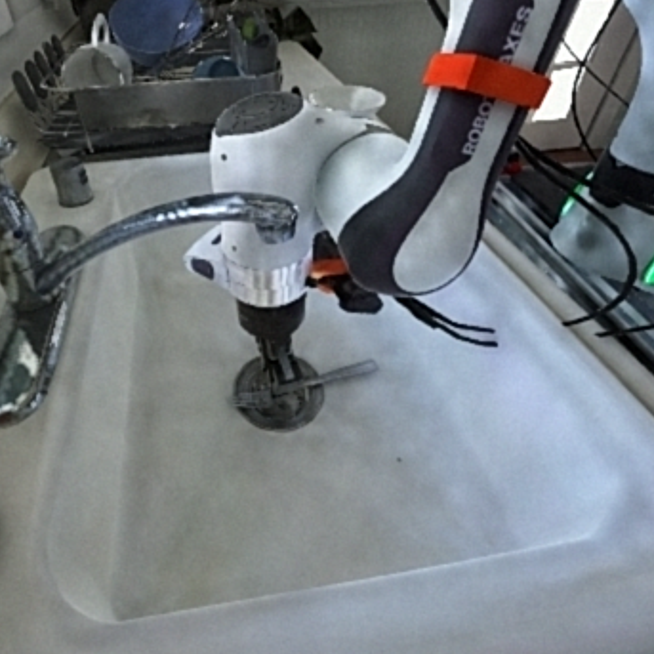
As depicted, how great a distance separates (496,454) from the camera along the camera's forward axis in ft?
1.562

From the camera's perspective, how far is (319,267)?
42.6 cm

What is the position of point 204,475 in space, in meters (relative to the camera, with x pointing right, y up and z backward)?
(-0.147, -0.158, -0.490)

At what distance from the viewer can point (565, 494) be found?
1.318ft

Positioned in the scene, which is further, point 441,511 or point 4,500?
point 441,511

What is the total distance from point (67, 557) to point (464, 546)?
0.358m

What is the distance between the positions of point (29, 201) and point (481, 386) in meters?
0.581

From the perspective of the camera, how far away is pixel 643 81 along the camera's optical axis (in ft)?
1.700

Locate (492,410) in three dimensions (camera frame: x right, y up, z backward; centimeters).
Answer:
(14.7, -7.0, -46.9)

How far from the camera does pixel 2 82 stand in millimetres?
520

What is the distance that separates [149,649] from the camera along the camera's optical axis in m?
0.228

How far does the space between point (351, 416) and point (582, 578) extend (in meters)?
0.303

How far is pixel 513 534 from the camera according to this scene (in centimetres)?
46.8

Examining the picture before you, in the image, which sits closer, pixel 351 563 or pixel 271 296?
pixel 271 296

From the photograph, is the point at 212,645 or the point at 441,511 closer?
the point at 212,645

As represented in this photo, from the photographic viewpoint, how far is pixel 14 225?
283 millimetres

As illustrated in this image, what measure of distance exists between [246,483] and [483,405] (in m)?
0.261
